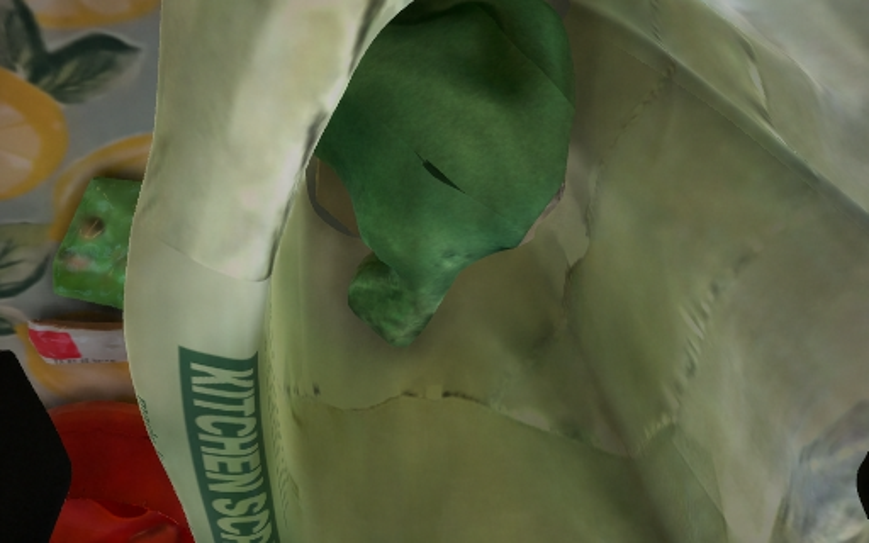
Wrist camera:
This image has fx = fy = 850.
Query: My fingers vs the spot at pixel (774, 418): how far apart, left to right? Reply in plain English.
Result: The side offset from the fingertips to the spot at pixel (774, 418) works out to 3 inches right.
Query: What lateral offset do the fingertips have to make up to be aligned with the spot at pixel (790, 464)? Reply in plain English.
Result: Centering the tool tip on the spot at pixel (790, 464) calls for a sideways translation of 4 inches right.
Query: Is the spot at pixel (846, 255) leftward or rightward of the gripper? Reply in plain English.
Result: Relative to the end effector, the spot at pixel (846, 255) falls on the right.
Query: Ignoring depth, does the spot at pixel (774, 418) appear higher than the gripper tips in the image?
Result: No.
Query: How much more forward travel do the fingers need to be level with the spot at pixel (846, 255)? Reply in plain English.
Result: The fingertips would draw level with the spot at pixel (846, 255) after a forward move of 4 inches.
